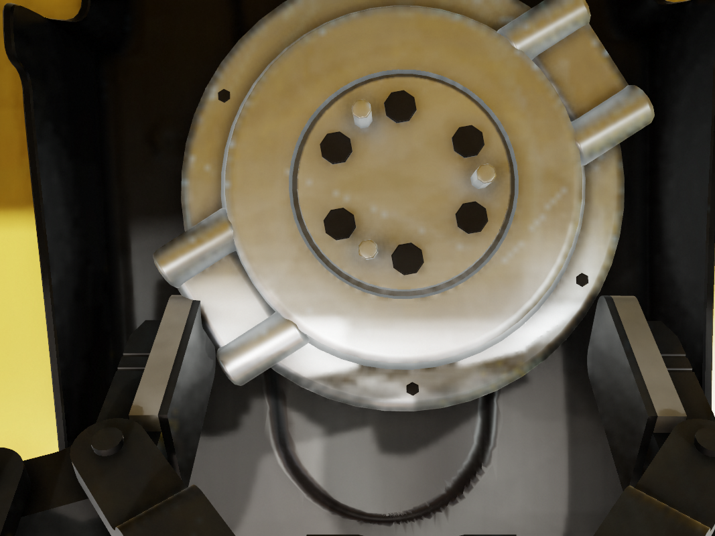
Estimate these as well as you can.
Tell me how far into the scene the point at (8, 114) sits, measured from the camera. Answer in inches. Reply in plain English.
The z-distance from the camera to the point at (8, 114) is 8.5 in.
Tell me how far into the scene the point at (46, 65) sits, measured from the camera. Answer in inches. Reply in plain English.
The z-distance from the camera to the point at (46, 65) is 6.6 in.
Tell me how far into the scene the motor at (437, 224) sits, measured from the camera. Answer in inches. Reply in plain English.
The z-distance from the camera to the motor at (437, 224) is 6.1 in.
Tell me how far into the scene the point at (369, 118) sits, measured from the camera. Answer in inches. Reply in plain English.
The z-distance from the camera to the point at (369, 118) is 5.9 in.
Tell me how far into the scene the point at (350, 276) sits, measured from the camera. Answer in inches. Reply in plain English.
The z-distance from the camera to the point at (350, 276) is 6.2 in.
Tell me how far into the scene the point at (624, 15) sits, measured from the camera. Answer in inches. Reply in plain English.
The z-distance from the camera to the point at (624, 15) is 7.4 in.
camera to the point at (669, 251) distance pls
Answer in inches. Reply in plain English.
From where the picture was taken, the point at (669, 251) is about 7.1 in away.
